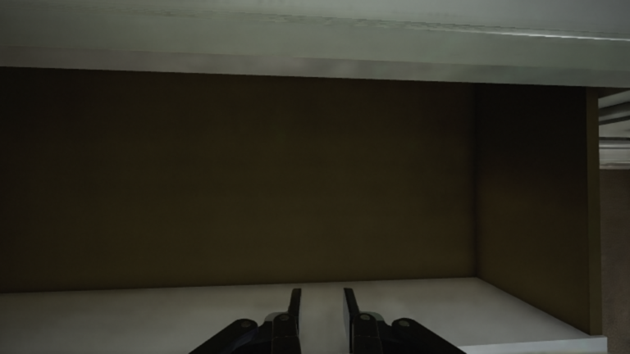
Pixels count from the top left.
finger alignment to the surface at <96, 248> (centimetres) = left by 23.4 / up by 0.8
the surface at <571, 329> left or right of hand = right
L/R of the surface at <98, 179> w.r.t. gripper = left
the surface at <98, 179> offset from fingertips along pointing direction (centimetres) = 10.3
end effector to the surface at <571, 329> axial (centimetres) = 2.4
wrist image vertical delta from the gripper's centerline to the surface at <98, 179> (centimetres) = up by 8.1
